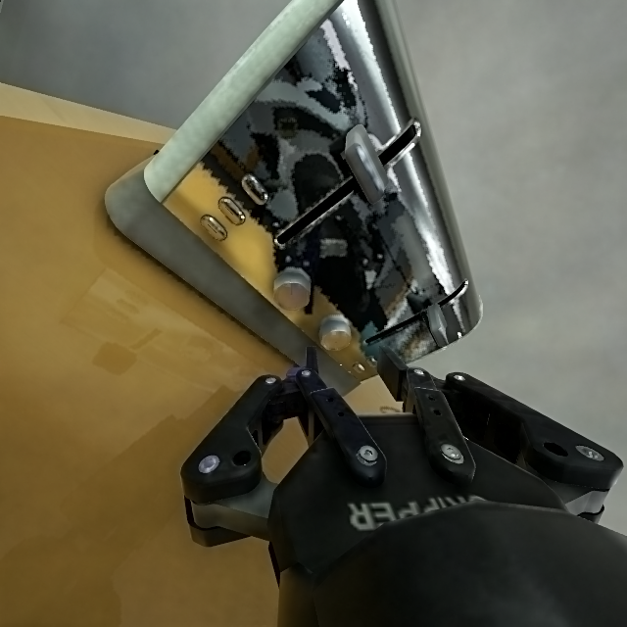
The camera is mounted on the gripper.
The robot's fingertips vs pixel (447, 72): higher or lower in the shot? lower
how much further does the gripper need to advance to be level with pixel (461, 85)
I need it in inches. 9.1
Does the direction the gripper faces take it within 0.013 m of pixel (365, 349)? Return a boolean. false
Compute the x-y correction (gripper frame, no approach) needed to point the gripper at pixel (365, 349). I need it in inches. 1.1 right / 0.5 down
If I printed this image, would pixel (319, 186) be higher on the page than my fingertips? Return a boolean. true
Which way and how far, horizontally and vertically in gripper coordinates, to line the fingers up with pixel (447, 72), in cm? 17.2 right / 32.1 up
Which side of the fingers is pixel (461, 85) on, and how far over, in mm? 196 right
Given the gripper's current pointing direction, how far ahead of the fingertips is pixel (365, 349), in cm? 4.2
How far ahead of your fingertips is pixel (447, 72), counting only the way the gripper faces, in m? 0.231
